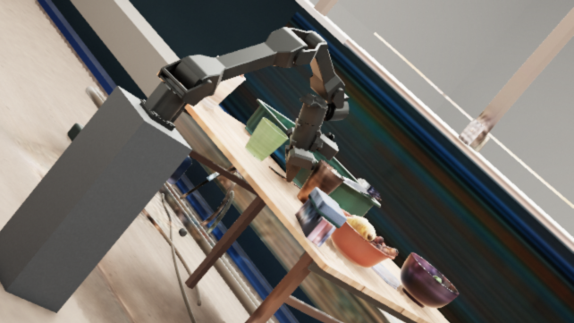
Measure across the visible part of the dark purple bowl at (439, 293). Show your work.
Physical size ≈ 13.2 cm
Edge pixels: (402, 265), (446, 305)
Size in pixels = √((446 - 402)² + (305 - 265)²) = 59 px
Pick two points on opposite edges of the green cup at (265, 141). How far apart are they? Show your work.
Physical size ≈ 6.6 cm
Edge pixels: (254, 130), (274, 150)
Size in pixels = √((274 - 254)² + (150 - 130)²) = 28 px
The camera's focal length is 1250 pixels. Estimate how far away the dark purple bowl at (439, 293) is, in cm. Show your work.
Depth = focal length × physical size / size in pixels = 1250 × 13.2 / 59 = 279.7 cm
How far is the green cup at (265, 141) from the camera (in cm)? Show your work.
Depth = focal length × physical size / size in pixels = 1250 × 6.6 / 28 = 294.6 cm
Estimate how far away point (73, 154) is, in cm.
249.6
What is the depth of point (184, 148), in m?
2.472
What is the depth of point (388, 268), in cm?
295.8
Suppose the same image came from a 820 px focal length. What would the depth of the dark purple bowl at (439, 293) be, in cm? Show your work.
Depth = focal length × physical size / size in pixels = 820 × 13.2 / 59 = 183.5 cm
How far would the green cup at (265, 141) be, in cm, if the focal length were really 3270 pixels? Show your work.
Depth = focal length × physical size / size in pixels = 3270 × 6.6 / 28 = 770.8 cm
